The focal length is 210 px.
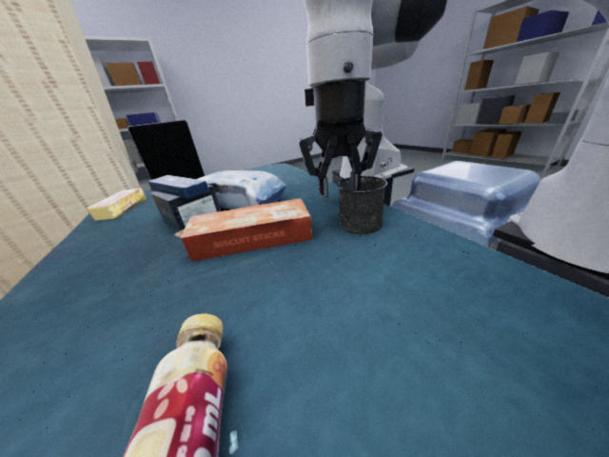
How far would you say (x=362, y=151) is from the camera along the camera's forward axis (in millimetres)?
620

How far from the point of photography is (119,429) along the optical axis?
0.176 m

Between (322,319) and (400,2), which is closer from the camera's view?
(322,319)

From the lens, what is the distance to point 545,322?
0.719 ft

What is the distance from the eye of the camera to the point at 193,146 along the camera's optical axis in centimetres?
177.9

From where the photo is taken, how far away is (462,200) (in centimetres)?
49.9

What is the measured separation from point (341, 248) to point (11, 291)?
54.8 centimetres

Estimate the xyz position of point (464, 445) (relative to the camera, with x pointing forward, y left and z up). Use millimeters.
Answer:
(149, -112, -152)

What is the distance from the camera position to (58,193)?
701mm

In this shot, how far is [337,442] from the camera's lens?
157 mm

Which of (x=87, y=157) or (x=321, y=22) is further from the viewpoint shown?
(x=87, y=157)

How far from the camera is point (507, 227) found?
0.353 metres

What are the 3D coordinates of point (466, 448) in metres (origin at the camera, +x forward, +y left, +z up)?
(0.147, -0.112, -0.153)

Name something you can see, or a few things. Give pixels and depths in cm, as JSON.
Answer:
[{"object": "orange box", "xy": [284, 219], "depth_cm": 36.9}, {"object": "yellow snack box", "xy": [101, 212], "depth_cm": 57.8}, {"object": "dark blue box", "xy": [162, 183], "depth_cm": 46.8}, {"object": "black pen holder", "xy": [358, 222], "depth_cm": 38.7}]

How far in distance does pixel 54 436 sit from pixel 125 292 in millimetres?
175

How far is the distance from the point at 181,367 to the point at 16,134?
3.097 feet

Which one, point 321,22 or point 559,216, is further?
point 559,216

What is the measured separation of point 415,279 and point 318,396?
189 millimetres
